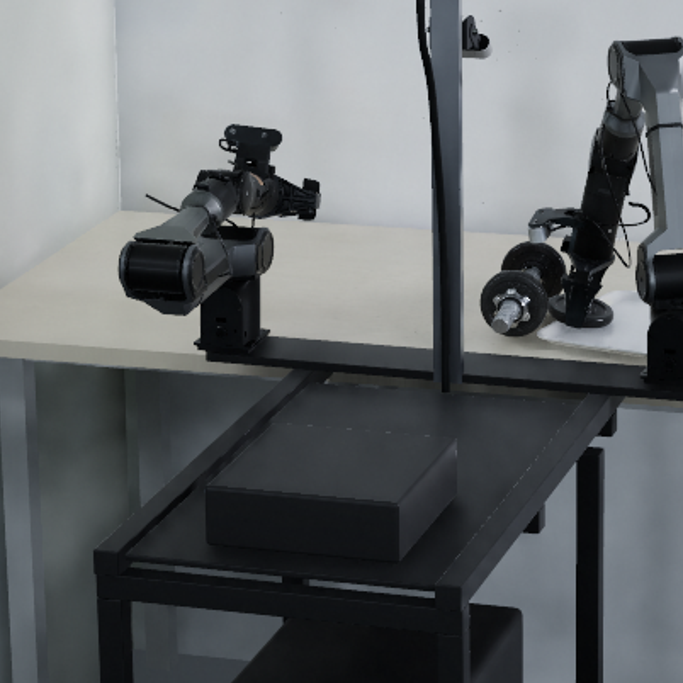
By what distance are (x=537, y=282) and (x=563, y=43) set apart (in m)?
0.58

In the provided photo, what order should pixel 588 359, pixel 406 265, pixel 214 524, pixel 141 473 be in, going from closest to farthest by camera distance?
pixel 214 524 → pixel 588 359 → pixel 406 265 → pixel 141 473

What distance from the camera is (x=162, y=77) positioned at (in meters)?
5.14

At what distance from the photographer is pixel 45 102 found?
490.1 cm

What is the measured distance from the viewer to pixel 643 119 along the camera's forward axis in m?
4.39

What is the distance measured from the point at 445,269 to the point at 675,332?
11.92 inches

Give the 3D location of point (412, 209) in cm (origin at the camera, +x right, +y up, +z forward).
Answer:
(10.9, 20.4, 507.7)

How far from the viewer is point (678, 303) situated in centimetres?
417.8

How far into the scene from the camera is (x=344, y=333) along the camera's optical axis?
4.55 meters

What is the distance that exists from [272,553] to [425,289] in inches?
44.00

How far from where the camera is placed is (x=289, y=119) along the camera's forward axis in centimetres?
509.6

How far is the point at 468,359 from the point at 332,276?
0.56 metres

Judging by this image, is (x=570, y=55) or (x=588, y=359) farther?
(x=570, y=55)

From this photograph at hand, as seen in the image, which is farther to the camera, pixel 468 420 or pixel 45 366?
pixel 45 366

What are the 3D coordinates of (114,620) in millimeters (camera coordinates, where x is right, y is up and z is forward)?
(-256, -316, 3714)

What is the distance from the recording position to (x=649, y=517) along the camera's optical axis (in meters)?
5.11

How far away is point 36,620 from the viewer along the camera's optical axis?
478.7 centimetres
